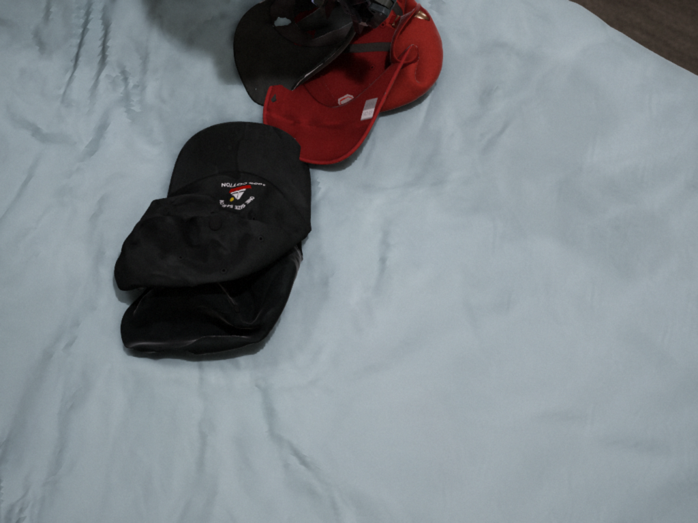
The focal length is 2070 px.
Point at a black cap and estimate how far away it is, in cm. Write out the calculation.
Pixel: (232, 211)
Opposite edges: (147, 207), (311, 199)
Apparent size = √((311 − 147)² + (207 − 199)²) = 164 px
Real size ≈ 20.3 cm
Depth = focal length × real size ÷ apparent size = 2070 × 20.3 ÷ 164 = 256.2 cm
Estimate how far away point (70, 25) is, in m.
2.51
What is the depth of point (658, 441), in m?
2.38
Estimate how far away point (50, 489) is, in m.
2.31
